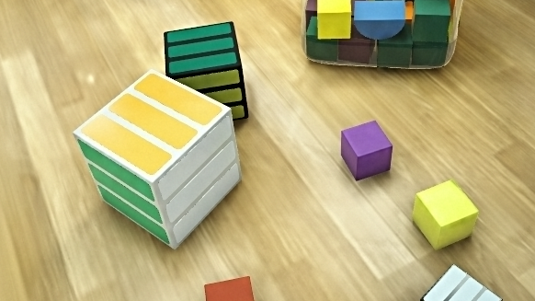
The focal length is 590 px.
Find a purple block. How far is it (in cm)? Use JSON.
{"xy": [367, 156], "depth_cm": 38.3}
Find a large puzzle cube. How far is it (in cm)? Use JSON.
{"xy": [141, 142], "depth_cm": 34.6}
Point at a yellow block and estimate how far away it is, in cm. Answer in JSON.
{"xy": [434, 215], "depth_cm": 34.4}
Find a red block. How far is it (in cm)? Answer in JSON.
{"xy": [232, 298], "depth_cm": 31.9}
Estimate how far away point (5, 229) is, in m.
0.397
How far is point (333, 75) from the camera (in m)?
0.475
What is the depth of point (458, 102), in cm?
44.1
